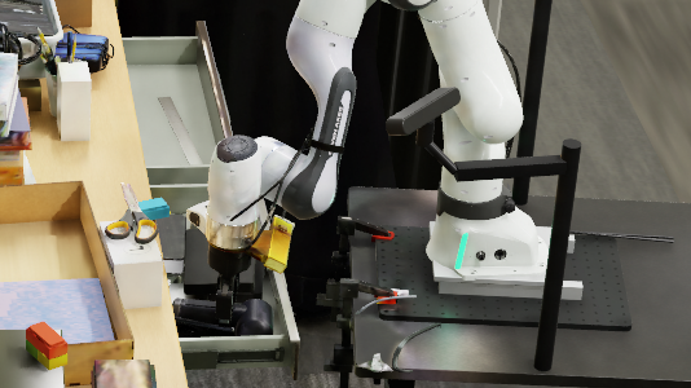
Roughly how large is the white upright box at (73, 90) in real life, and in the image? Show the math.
Real size ≈ 14.0 cm
Edges: (73, 63), (73, 140)
Size in the image = 140 - 63 = 77 px
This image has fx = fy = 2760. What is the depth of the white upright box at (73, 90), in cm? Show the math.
Distance from the camera = focal length * real size / size in the image = 2760 * 14.0 / 77 = 501.8 cm
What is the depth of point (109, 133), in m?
5.03
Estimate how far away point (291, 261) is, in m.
6.33
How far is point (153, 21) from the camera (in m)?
5.95
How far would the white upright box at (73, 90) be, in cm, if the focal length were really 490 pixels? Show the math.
Distance from the camera = focal length * real size / size in the image = 490 * 14.0 / 77 = 89.1 cm
